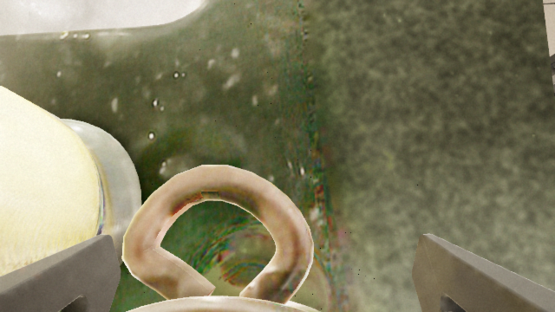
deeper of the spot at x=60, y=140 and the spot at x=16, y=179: spot at x=60, y=140
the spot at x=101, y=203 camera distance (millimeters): 182
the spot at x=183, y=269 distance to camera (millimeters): 138
